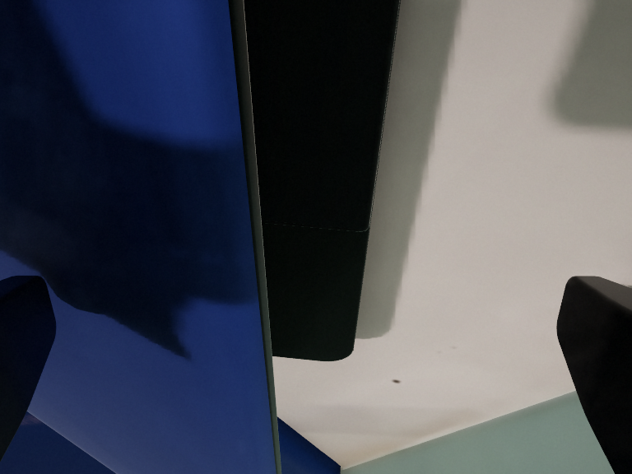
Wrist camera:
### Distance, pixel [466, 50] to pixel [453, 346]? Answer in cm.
14.6 cm

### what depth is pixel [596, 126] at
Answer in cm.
16.8 cm

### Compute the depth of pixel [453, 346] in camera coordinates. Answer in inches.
10.6 in

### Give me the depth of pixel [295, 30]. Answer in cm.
13.6 cm

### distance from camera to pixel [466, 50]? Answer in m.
0.154 m

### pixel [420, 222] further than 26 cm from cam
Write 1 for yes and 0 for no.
0

